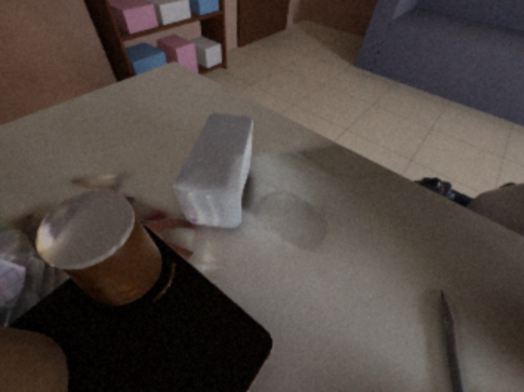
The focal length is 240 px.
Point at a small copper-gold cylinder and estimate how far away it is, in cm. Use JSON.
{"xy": [92, 247], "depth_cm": 10.9}
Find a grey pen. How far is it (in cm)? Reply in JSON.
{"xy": [453, 366], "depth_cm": 19.3}
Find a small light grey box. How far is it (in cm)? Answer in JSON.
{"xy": [202, 187], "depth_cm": 22.5}
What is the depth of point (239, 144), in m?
0.268
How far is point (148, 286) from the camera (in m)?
0.151
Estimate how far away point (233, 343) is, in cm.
13.8
